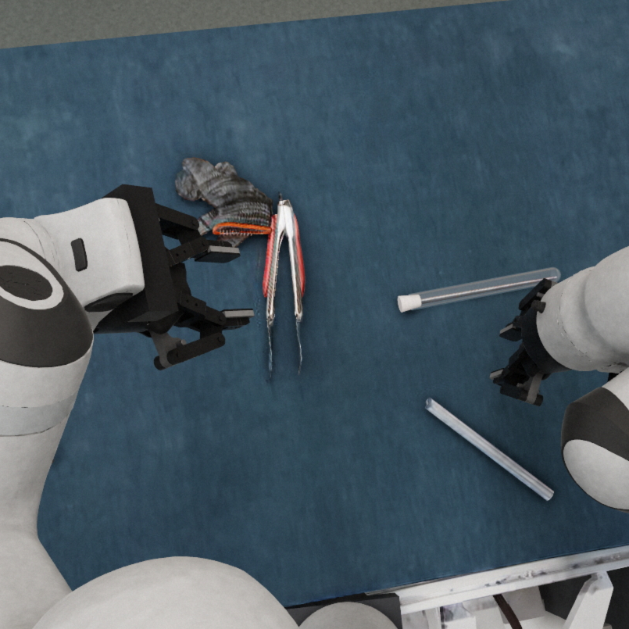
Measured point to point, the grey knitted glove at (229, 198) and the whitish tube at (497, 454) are 0.46m apart.
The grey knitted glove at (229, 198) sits 1.00m from the camera.
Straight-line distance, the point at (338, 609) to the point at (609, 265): 0.51m.
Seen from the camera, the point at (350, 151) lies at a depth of 1.05m.
